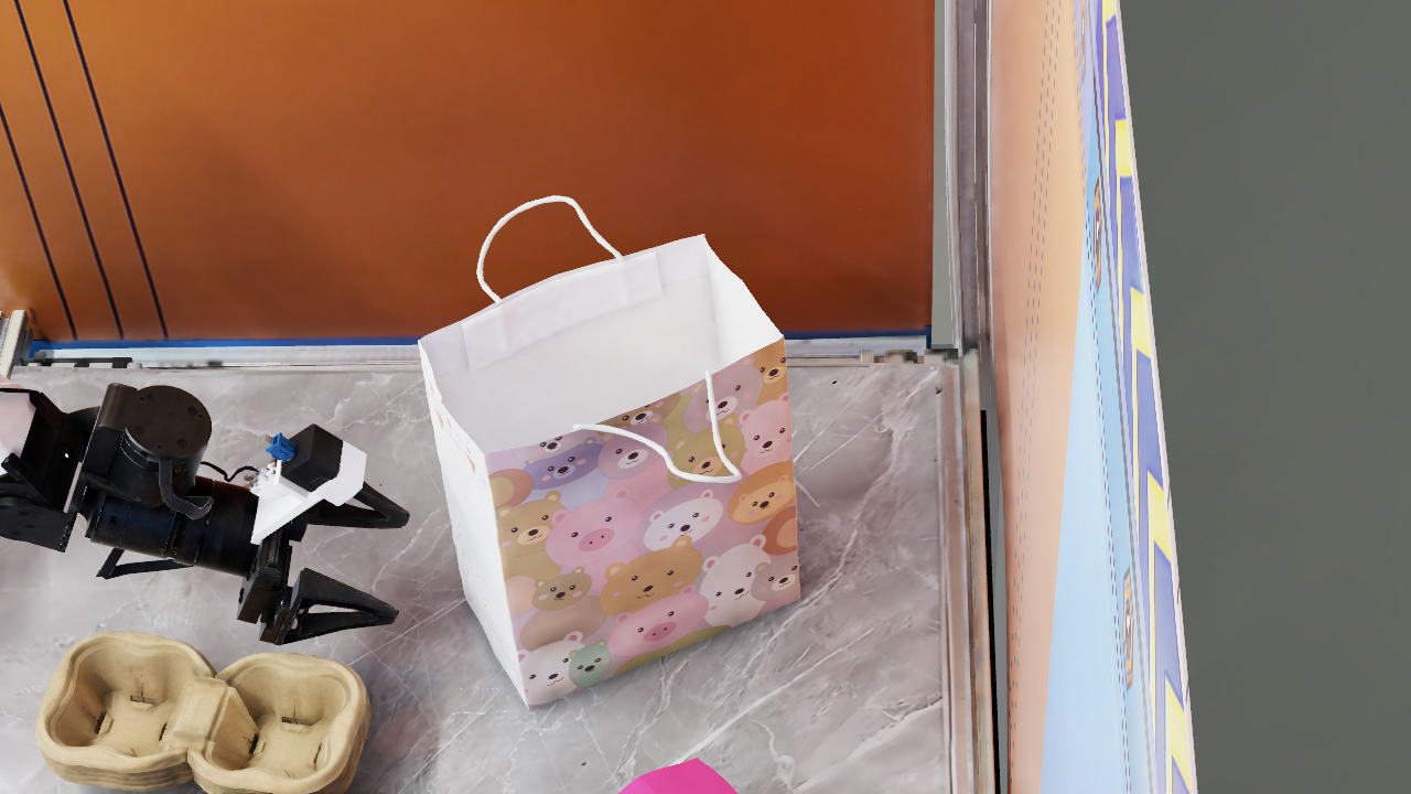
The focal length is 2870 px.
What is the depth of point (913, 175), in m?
2.110
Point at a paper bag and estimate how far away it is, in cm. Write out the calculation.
Location: (656, 502)
Edges: (442, 471), (789, 407)
Size in pixels = √((789 − 442)² + (471 − 407)²) = 353 px
Real size ≈ 23.3 cm
Depth = focal length × real size / size in pixels = 2870 × 23.3 / 353 = 189.4 cm
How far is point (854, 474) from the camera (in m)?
2.098
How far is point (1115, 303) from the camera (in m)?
1.072
